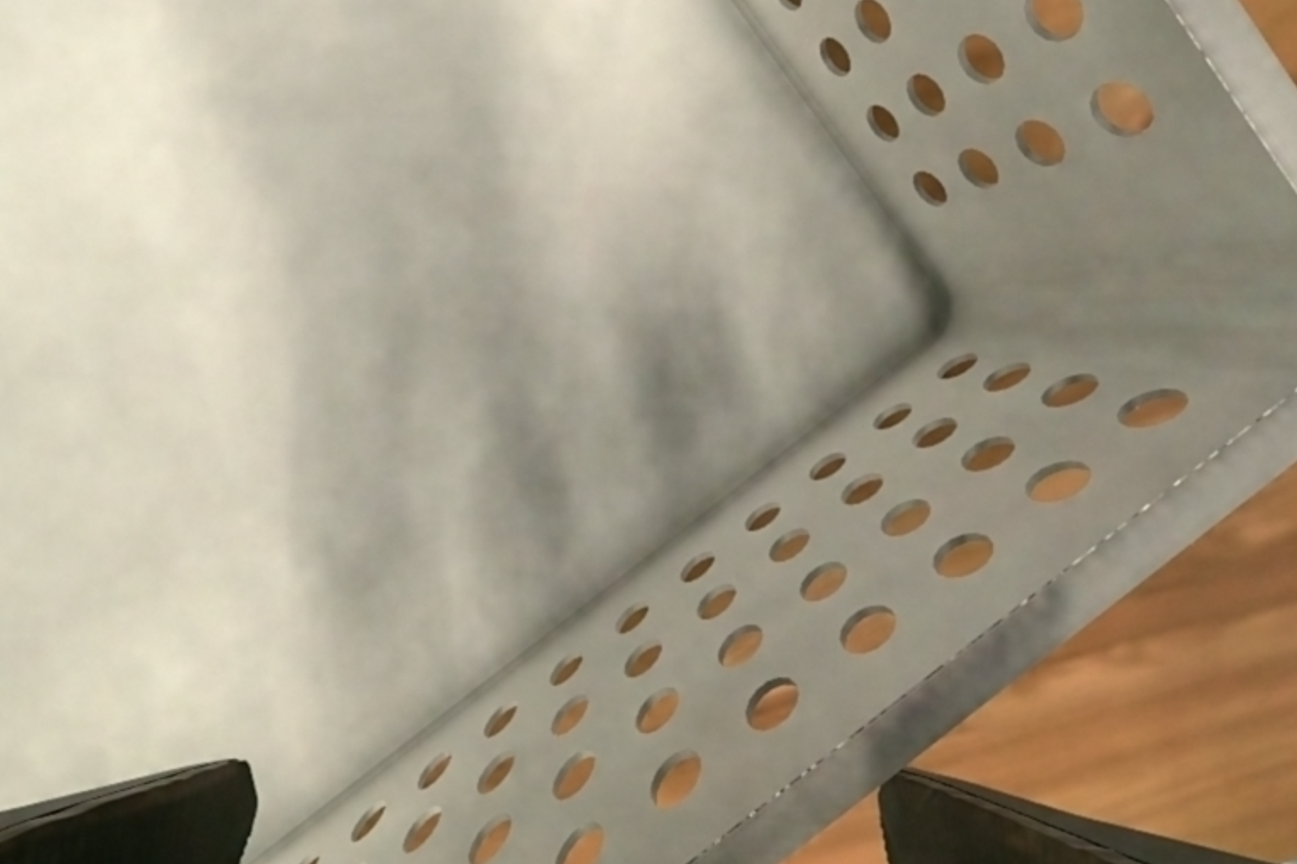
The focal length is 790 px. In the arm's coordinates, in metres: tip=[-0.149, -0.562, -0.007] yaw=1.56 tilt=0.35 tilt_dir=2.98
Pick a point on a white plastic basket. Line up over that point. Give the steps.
White plastic basket: pixel (403, 121)
Spot straight below the gripper: (570, 611)
Gap right in the image ≈ -0.032 m
Gap up in the image ≈ 0.099 m
Image right, in the arm's axes = (cos(yaw), sin(yaw)) = (cos(1.56), sin(1.56)) = (0.011, 1.000)
Image up, in the arm's axes = (-sin(yaw), cos(yaw)) = (-1.000, 0.011)
Move = gap right × image right + gap up × image up = -0.032 × (0.011, 1.000) + 0.099 × (-1.000, 0.011) = (-0.099, -0.031) m
Goal = tip + move = (-0.149, -0.562) + (-0.099, -0.031) = (-0.248, -0.593) m
Length of the move = √((-0.099)² + (-0.031)²) = 0.104 m
Lined up before moving (within 0.02 m)? 0.104 ≥ 0.02, so no
